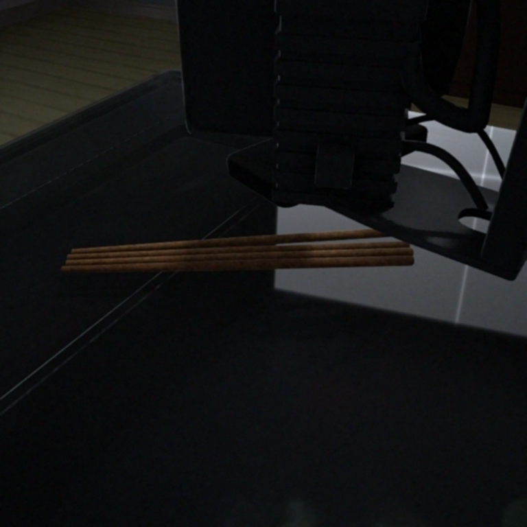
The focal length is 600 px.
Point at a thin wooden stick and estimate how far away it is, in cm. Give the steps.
Pixel: (287, 265)
Edges: (61, 269), (414, 260)
Size in the image = sqrt((414 - 61)**2 + (269 - 260)**2) = 353 px
Real size ~ 23.8 cm
Depth = focal length * real size / size in the image = 600 * 23.8 / 353 = 40.5 cm
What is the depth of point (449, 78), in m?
0.251
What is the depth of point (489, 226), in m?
0.177
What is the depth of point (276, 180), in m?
0.205
